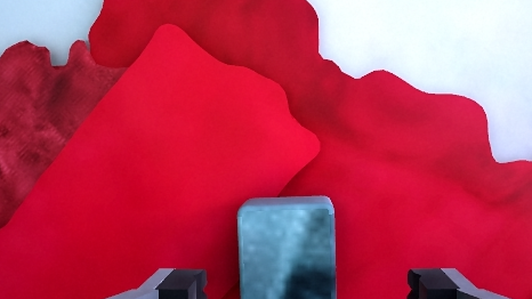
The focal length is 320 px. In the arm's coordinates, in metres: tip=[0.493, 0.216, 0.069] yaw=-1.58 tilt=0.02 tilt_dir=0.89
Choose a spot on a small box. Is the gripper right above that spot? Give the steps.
Small box: pixel (277, 292)
Where the gripper would land: (307, 248)
Gap right in the image ≈ -0.015 m
Gap up in the image ≈ -0.021 m
Image right, in the arm's axes = (cos(yaw), sin(yaw)) = (cos(-1.58), sin(-1.58)) = (-0.009, -1.000)
Image up, in the arm's axes = (-sin(yaw), cos(yaw)) = (1.000, -0.009)
Move = gap right · image right + gap up · image up = -0.015 · (-0.009, -1.000) + (-0.021) · (1.000, -0.009) = (-0.021, 0.015) m
New position = tip + move = (0.493, 0.216) + (-0.021, 0.015) = (0.472, 0.231) m
Length of the move = √((-0.021)² + 0.015²) = 0.026 m
Lined up (within 0.02 m)? 0.026 ≥ 0.02, so no
